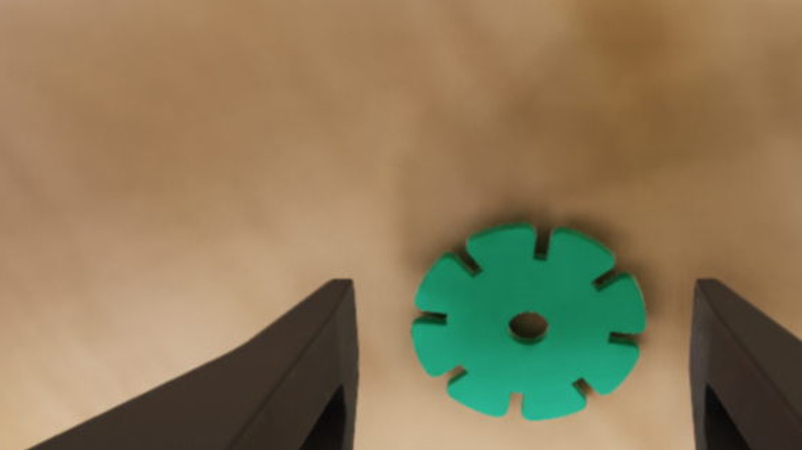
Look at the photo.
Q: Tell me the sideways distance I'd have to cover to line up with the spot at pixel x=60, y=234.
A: Left by 6 cm
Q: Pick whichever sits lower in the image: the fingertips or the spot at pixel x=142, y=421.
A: The spot at pixel x=142, y=421
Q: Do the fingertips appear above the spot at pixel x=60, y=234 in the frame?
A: No
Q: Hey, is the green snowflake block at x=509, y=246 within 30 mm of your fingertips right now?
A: Yes
